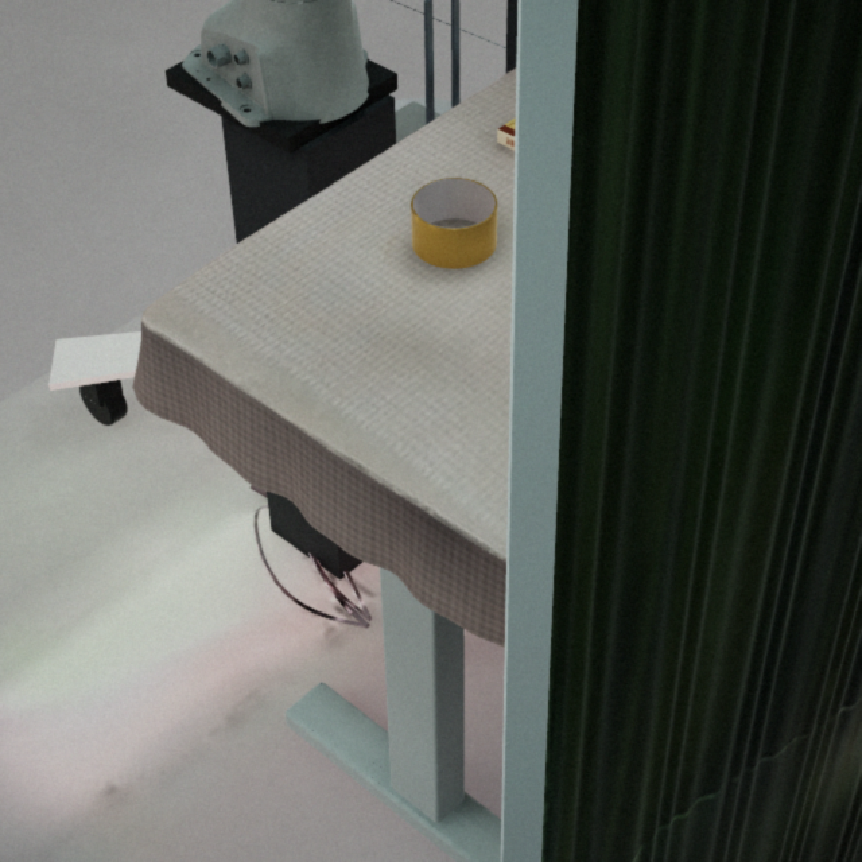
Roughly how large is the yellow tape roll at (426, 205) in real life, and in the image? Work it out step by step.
Actual span ≈ 8.5 cm
Edges: (411, 223), (496, 223)
Apparent span = 496 - 411 = 85 px
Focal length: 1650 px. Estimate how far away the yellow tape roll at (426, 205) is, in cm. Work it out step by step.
Distance from the camera = focal length * actual span / apparent span = 1650 * 8.5 / 85 = 165.0 cm
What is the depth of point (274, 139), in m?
1.798
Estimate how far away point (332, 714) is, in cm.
209.8
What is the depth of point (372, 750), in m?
2.058
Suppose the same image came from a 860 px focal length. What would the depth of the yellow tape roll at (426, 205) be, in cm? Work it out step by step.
Distance from the camera = focal length * actual span / apparent span = 860 * 8.5 / 85 = 86.0 cm
